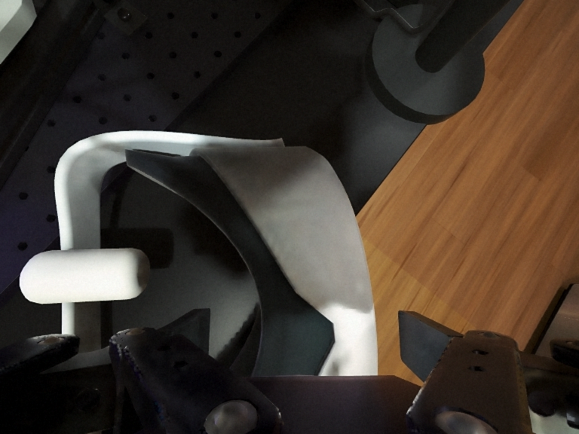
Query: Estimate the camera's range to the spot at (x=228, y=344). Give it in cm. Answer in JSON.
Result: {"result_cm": 19.0}
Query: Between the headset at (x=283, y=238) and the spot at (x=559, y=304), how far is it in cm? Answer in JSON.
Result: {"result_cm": 143.0}
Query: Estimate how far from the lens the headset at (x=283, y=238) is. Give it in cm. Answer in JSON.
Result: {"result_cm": 11.6}
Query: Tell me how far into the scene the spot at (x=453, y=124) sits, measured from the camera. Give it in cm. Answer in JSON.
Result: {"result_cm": 108.9}
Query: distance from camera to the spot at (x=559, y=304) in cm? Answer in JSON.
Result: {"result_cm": 98.8}
